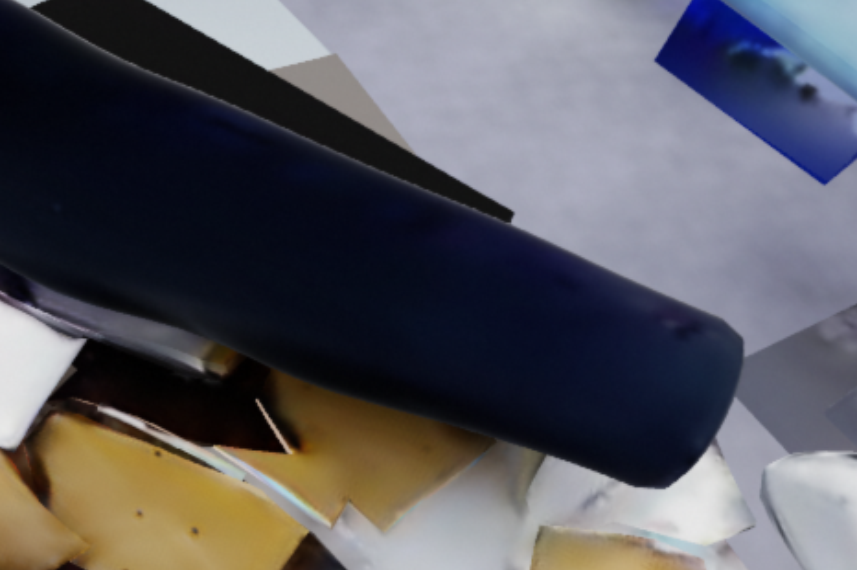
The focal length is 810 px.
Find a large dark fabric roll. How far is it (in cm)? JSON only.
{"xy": [639, 392], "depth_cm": 48.5}
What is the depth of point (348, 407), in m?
0.63
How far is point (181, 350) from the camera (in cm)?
61.4
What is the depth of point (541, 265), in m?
0.51
